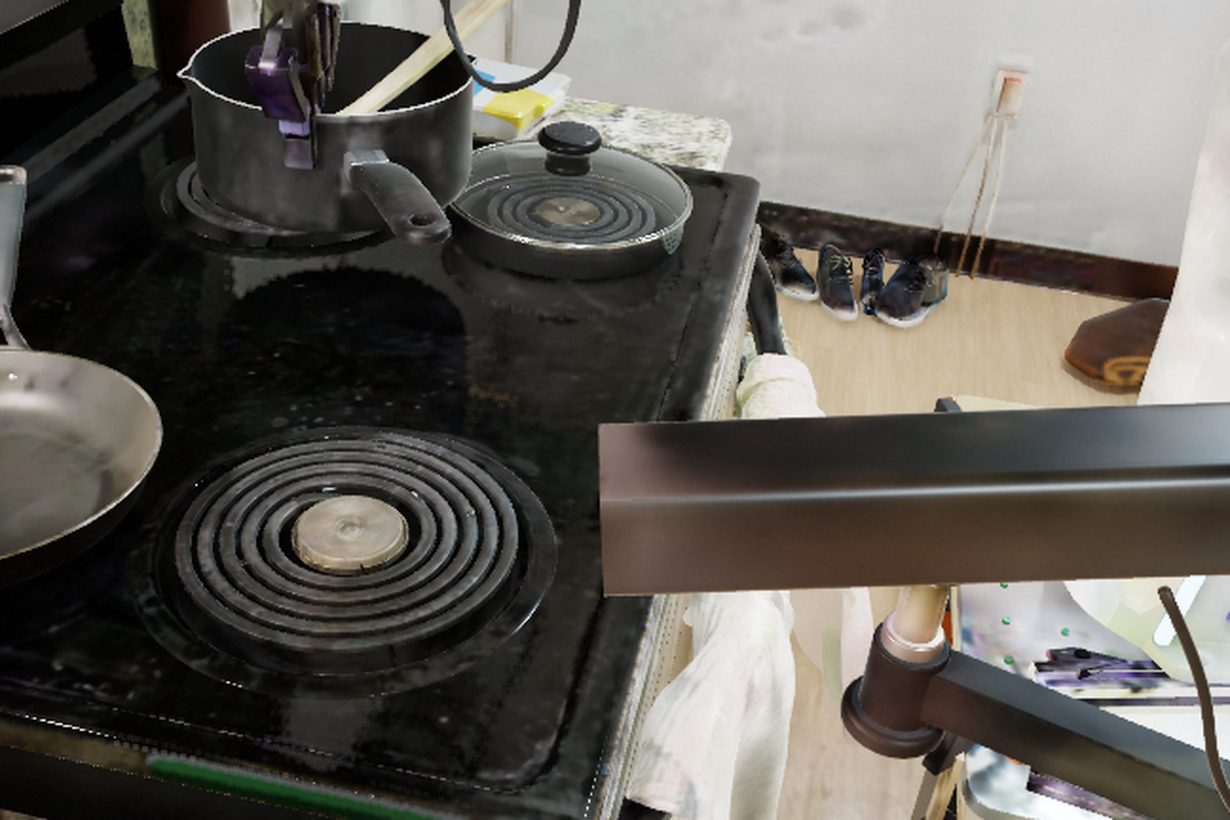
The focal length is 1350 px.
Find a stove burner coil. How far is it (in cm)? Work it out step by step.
Location: (365, 547)
Endpoints: (184, 515), (510, 570)
Size in pixels = sqrt((510 - 184)^2 + (570 - 515)^2) = 331 px
Actual size: about 18.8 cm
Depth = focal length * actual size / size in pixels = 1350 * 18.8 / 331 = 76.7 cm
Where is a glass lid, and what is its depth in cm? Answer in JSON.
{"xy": [581, 226], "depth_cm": 104.3}
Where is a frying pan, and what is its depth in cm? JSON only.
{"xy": [21, 431], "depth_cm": 80.7}
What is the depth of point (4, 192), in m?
0.911
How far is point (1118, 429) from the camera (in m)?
0.304
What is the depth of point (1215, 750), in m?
0.329
